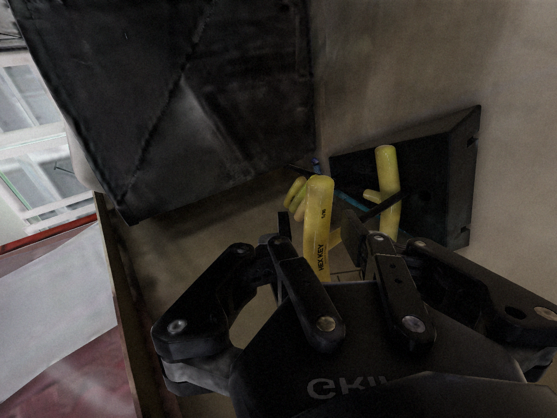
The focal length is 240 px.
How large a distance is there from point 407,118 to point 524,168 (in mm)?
118

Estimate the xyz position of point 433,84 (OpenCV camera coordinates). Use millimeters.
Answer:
(158, -127, 248)

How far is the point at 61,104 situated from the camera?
0.233 metres

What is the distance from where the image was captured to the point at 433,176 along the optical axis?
0.239 metres

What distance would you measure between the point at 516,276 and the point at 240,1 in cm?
43.4

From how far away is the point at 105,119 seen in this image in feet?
0.836

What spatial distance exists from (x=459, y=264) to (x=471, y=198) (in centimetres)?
20.2

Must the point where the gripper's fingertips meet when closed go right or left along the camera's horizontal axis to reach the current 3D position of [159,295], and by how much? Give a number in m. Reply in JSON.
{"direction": "left", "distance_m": 0.160}

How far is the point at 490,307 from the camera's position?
0.084 metres

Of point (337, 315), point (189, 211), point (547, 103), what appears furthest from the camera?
point (189, 211)

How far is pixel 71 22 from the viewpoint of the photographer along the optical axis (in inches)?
9.11

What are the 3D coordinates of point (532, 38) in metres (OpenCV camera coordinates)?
(0.192, -0.129, 0.185)

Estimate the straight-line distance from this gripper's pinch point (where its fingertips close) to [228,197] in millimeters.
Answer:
296

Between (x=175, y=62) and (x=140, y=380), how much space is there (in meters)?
0.304

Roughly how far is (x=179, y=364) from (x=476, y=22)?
12.32 inches

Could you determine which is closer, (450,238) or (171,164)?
(450,238)

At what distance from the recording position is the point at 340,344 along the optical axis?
70mm

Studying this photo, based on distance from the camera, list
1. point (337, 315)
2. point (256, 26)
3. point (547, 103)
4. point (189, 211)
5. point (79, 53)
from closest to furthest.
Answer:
point (337, 315) < point (547, 103) < point (79, 53) < point (256, 26) < point (189, 211)

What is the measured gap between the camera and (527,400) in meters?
0.038

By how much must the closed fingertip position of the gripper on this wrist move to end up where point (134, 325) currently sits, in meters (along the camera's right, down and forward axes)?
(-0.164, 0.103, 0.064)

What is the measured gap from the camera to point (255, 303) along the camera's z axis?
26.2cm

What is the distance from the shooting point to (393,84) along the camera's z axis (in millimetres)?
281

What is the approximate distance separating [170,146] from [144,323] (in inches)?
7.72

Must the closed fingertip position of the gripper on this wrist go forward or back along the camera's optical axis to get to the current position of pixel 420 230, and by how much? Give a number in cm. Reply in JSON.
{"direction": "forward", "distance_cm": 10.5}

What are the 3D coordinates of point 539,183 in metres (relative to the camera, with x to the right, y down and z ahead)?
(0.228, -0.023, 0.213)

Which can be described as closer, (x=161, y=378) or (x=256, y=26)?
(x=161, y=378)

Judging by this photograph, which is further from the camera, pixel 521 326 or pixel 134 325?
pixel 134 325
